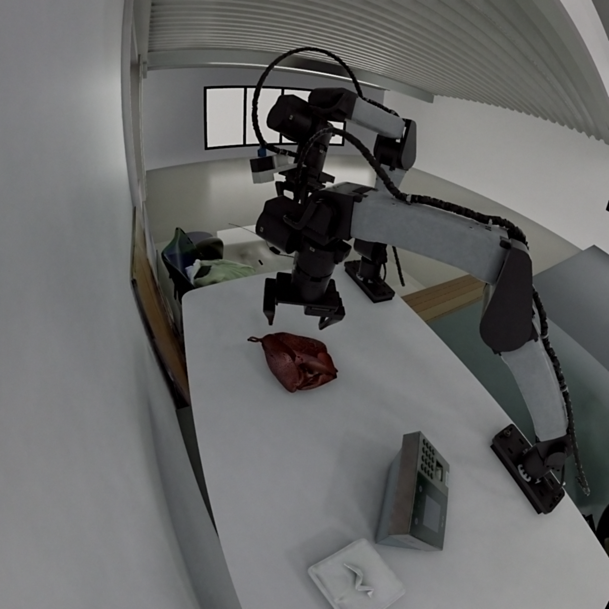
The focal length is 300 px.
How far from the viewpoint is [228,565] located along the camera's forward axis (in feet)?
0.960

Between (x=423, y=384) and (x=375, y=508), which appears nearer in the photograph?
(x=375, y=508)

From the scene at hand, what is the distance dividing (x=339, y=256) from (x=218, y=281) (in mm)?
1346

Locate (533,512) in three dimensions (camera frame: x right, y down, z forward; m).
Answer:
(0.412, 0.374, 0.327)

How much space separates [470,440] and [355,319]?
1.331 ft

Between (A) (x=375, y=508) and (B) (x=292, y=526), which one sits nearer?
(B) (x=292, y=526)

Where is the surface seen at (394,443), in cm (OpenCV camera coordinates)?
(16.0, 24.7, 47.2)

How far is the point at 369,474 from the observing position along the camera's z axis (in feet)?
1.395

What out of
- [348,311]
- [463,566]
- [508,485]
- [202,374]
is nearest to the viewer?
[463,566]

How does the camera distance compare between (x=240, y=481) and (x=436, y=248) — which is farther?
(x=240, y=481)

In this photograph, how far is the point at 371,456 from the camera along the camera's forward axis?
1.487 ft

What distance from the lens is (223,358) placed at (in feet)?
2.018

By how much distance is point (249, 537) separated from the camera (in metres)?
0.332

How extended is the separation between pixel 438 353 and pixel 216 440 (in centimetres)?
52.7

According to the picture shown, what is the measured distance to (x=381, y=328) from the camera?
2.371 ft

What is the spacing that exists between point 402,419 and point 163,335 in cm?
118.6

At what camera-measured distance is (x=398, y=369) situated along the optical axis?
2.017ft

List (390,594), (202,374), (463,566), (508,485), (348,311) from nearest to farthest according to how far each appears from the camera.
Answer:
(390,594)
(463,566)
(508,485)
(202,374)
(348,311)

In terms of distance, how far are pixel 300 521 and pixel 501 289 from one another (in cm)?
40.9

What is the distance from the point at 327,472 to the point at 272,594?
0.717ft

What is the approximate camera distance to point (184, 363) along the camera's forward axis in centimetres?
177.4

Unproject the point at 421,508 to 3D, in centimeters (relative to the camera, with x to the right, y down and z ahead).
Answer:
(14.8, 25.9, 29.5)

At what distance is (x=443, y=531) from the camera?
0.312 meters
